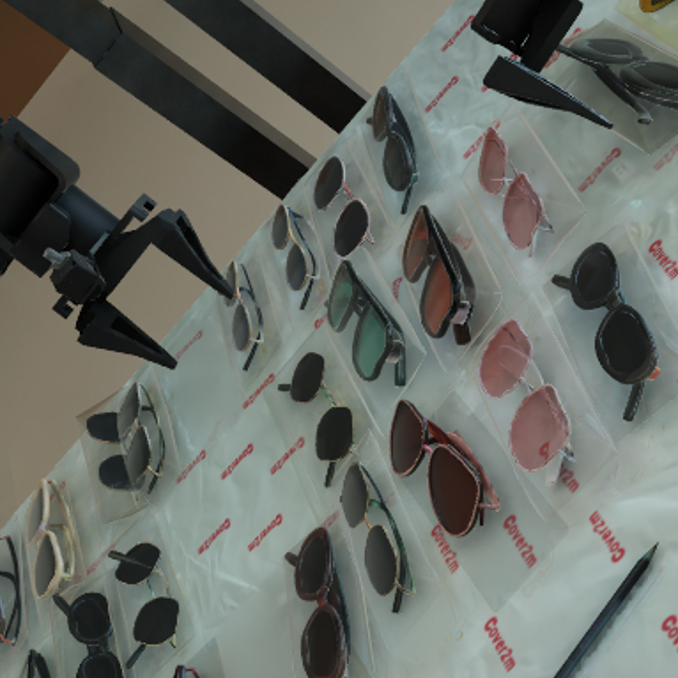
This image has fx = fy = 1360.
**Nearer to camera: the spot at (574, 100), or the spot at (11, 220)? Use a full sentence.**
Out of the spot at (574, 100) and the spot at (11, 220), closest to the camera is the spot at (574, 100).

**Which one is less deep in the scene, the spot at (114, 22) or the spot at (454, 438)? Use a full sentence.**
The spot at (114, 22) and the spot at (454, 438) differ in depth, and the closer of them is the spot at (454, 438).

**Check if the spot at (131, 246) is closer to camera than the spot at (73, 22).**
Yes

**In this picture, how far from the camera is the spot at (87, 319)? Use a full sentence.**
In this image, the depth of the spot at (87, 319) is roughly 104.2 cm.

